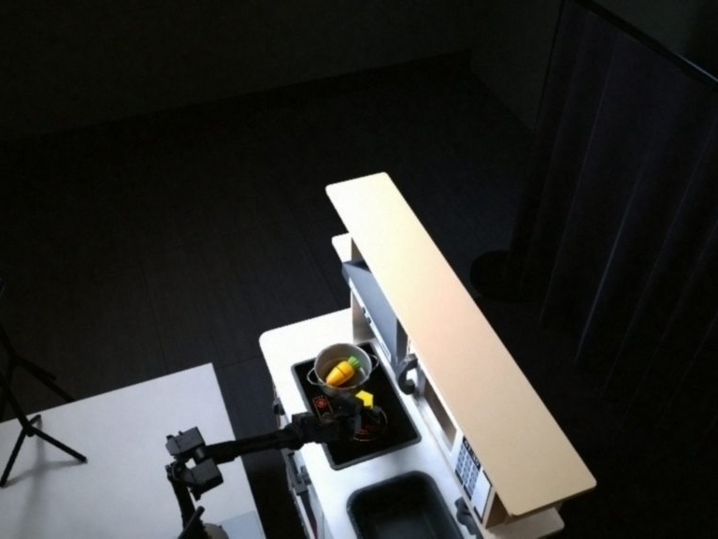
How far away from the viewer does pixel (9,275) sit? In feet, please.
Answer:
Approximately 8.4 ft.
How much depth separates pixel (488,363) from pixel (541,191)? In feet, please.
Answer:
Approximately 3.8 ft.
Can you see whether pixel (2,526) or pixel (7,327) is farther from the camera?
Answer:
Pixel (7,327).
